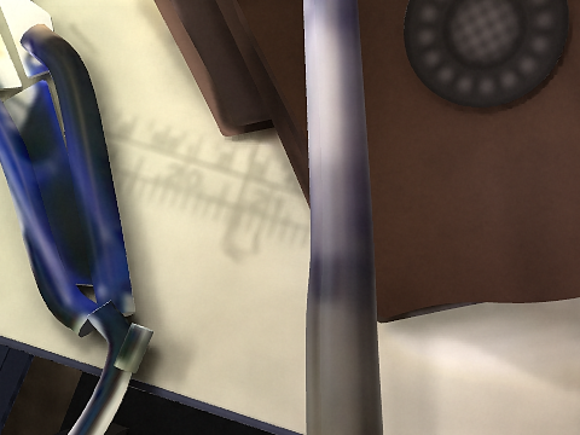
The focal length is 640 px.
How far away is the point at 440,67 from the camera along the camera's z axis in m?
0.139

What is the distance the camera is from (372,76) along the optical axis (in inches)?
5.68

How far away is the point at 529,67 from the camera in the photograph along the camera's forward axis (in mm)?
132

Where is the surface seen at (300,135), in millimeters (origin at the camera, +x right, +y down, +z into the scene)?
(3, -20, 158)

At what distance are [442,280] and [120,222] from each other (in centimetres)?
8.6

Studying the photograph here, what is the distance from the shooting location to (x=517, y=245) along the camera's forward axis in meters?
0.142

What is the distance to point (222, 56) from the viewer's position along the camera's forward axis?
17.0cm

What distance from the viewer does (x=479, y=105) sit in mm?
139

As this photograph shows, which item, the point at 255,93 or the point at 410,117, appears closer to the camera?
the point at 410,117

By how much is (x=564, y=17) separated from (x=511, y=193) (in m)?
0.038

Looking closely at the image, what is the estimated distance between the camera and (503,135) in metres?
0.140

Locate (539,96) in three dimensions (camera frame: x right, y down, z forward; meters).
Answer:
(0.054, -0.026, 0.135)

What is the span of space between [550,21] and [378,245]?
6.4 centimetres

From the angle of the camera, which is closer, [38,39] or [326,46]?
[326,46]

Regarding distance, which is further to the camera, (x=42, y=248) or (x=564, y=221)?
(x=42, y=248)

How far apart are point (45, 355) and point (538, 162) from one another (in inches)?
5.28

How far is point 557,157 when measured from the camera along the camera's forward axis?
135 mm

